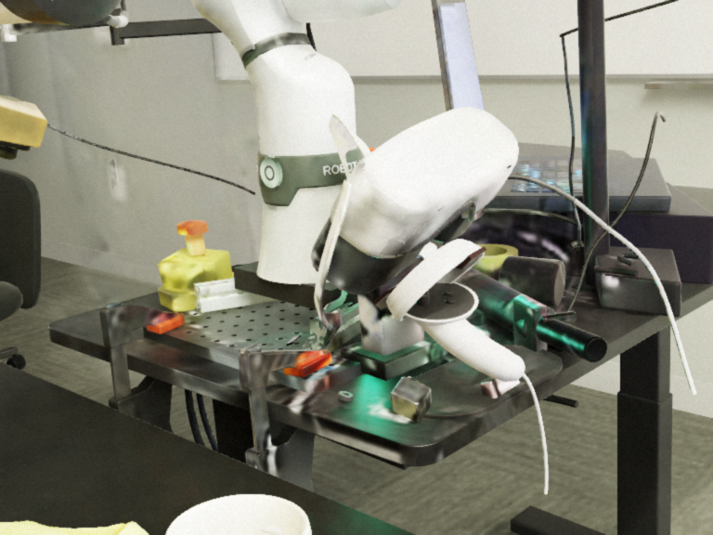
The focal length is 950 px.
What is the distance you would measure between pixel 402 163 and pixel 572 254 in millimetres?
480

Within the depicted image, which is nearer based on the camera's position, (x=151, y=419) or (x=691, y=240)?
(x=151, y=419)

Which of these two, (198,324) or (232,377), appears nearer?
(232,377)

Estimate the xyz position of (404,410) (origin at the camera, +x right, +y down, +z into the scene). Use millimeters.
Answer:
(42, 124, 829)

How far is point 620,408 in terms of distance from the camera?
5.892 ft

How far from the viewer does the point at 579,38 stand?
112.8 cm

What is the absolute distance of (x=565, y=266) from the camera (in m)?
1.25

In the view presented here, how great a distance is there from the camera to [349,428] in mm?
828

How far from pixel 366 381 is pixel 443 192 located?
0.702 feet

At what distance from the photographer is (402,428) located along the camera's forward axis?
0.82m

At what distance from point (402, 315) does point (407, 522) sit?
4.837ft

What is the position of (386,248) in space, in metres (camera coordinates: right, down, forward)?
(0.027, -0.017, 0.850)

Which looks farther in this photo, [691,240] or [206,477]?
[691,240]

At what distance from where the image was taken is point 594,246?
104.1 cm

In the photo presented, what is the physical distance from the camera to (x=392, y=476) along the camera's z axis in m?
2.41

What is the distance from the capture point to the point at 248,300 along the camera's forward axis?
115.1 cm

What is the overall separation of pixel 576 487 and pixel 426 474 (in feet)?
1.22
